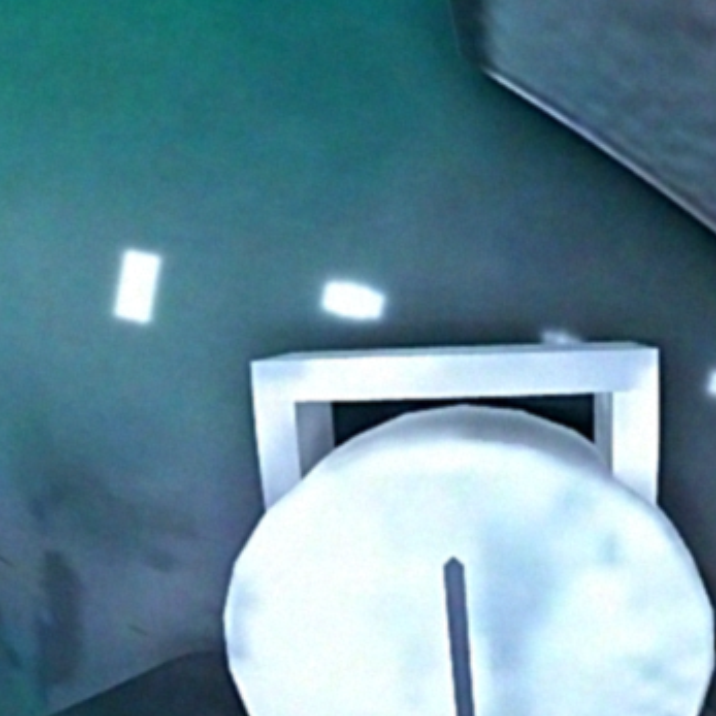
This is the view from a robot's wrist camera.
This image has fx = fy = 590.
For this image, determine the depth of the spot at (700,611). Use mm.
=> 53 mm
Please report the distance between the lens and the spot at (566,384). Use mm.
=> 60 mm
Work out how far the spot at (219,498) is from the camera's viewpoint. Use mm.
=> 97 mm
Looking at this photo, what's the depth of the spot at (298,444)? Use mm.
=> 68 mm
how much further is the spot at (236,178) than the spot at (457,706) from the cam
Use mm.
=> 31 mm
